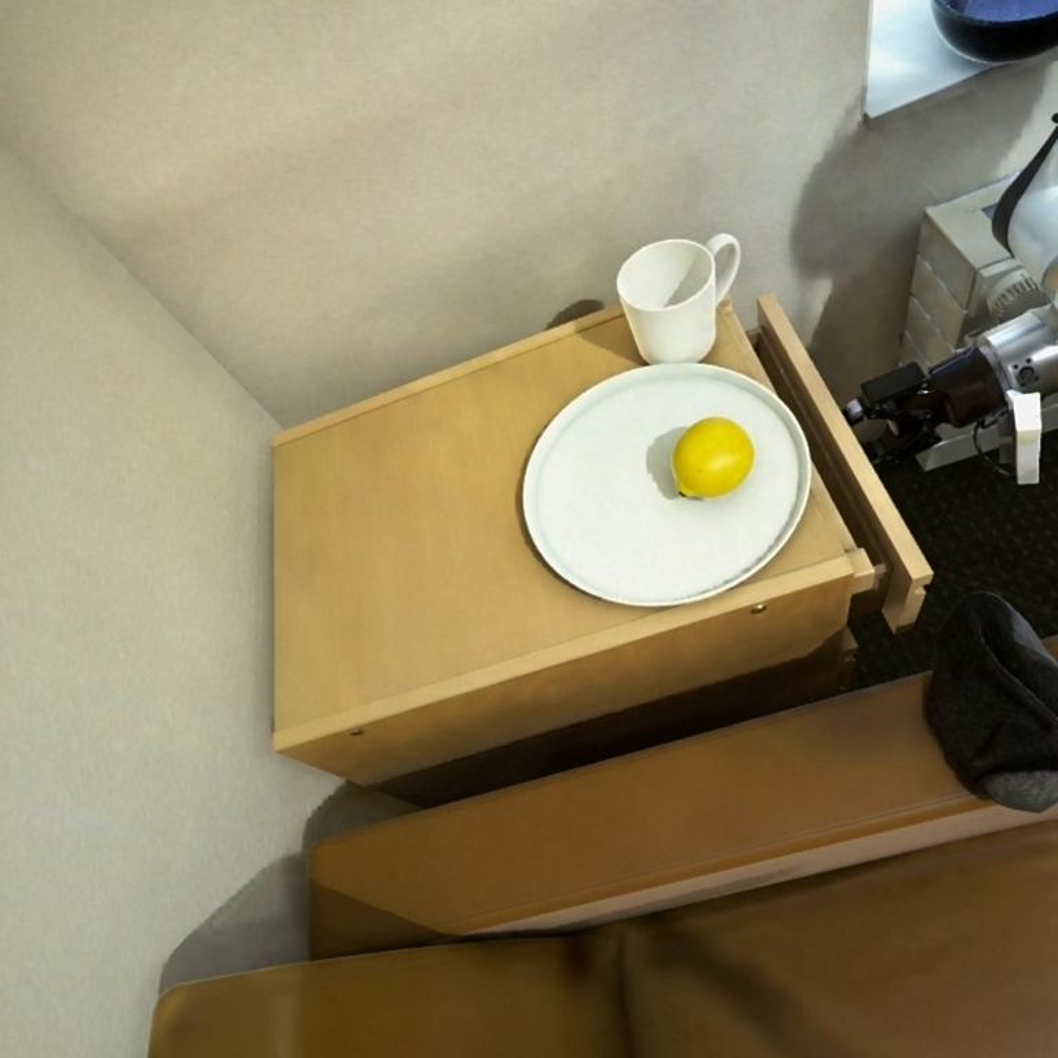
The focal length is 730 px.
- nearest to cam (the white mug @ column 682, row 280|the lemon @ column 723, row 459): lemon
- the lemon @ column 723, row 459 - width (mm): 71
